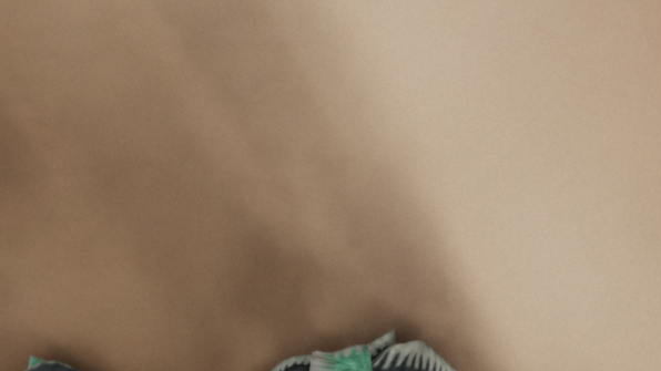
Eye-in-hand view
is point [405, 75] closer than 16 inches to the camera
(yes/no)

Yes.

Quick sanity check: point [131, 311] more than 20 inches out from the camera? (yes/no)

No.

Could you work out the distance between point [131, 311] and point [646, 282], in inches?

5.6 inches.

